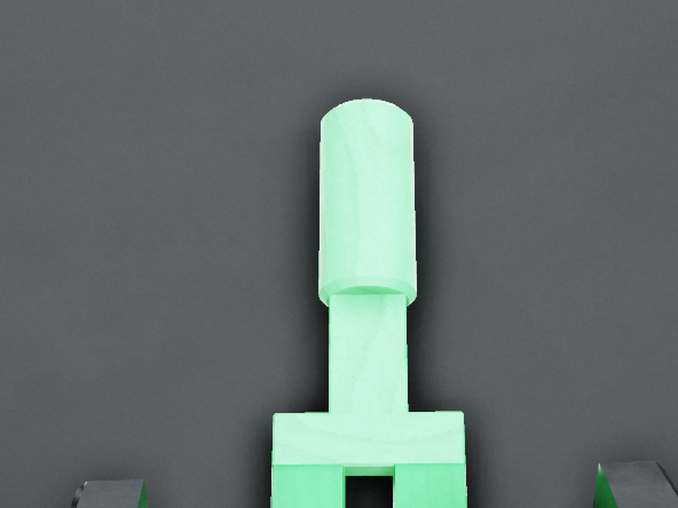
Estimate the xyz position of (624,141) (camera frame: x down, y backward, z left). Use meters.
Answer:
(-0.017, -0.195, -0.042)

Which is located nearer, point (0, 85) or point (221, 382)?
point (221, 382)

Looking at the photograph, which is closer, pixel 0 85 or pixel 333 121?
pixel 333 121

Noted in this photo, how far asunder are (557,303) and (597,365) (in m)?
0.011

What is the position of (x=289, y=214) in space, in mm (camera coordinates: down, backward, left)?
(-6, -191, 7)

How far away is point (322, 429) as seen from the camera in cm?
16.6

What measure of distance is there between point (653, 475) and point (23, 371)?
0.087 meters

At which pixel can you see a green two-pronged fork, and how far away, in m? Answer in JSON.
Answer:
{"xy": [381, 179], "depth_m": 0.177}

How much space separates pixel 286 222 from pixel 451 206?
0.078ft

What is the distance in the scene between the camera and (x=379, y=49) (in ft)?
0.672

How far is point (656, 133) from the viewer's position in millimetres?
196

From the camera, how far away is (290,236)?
0.189m

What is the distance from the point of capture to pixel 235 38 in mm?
207

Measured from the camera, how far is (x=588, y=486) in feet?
0.557

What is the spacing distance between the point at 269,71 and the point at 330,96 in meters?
0.011

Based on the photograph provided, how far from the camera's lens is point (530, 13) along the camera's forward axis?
0.207m

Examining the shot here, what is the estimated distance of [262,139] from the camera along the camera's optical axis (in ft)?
0.647
